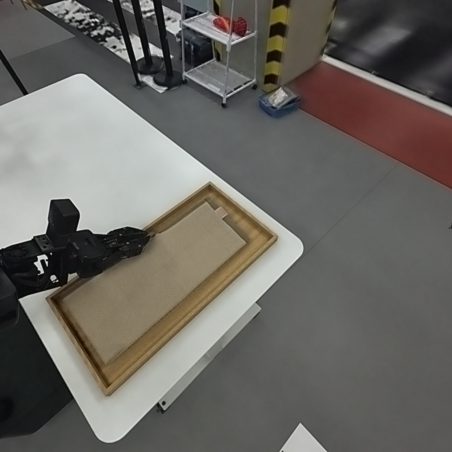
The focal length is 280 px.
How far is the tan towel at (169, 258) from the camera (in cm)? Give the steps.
Physical size ≈ 41.8 cm
Opposite edges: (82, 331), (226, 212)
Size in pixels = √((226 - 82)² + (331 - 212)²) = 187 px
Distance = focal length · physical size / size in pixels = 280 · 41.8 / 187 = 62.6 cm
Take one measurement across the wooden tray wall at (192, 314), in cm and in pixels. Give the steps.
Physical size ≈ 49.0 cm
Opposite edges: (104, 395), (276, 238)
Size in pixels = √((276 - 104)² + (395 - 238)²) = 233 px
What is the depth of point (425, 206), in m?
1.769
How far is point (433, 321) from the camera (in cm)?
137.4
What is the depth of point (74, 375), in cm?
55.7
